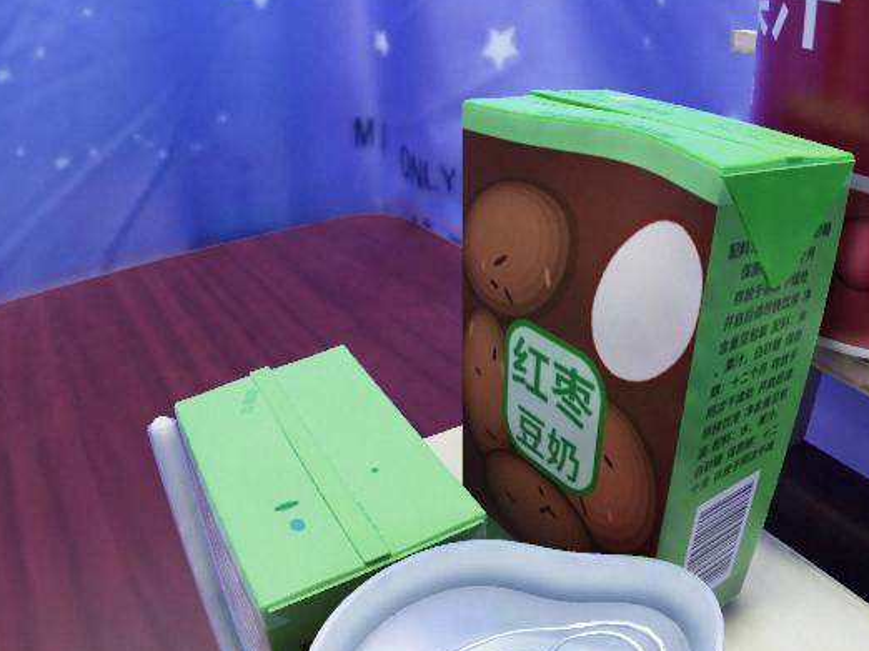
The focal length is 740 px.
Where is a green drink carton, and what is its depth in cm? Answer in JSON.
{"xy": [696, 262], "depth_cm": 10.3}
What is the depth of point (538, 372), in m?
0.141
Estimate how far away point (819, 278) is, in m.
0.121
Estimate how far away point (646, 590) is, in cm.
9.9
